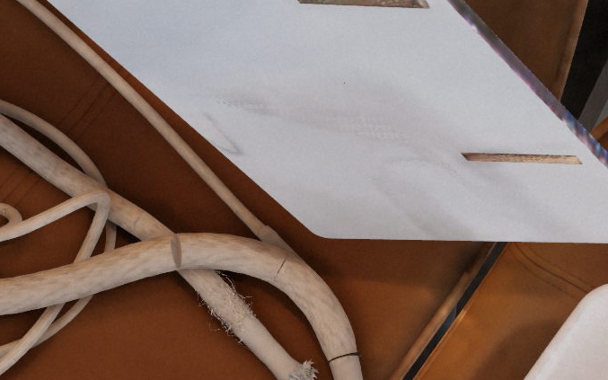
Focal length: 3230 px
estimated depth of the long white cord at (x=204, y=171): 1.69 metres.
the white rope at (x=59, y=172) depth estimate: 1.68 metres.
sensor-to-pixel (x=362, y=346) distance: 1.65 metres.
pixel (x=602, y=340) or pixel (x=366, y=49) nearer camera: Pixel (x=366, y=49).
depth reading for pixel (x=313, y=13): 1.33 metres.
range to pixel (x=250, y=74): 1.41 metres.
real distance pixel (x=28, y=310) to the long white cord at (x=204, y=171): 0.12 metres.
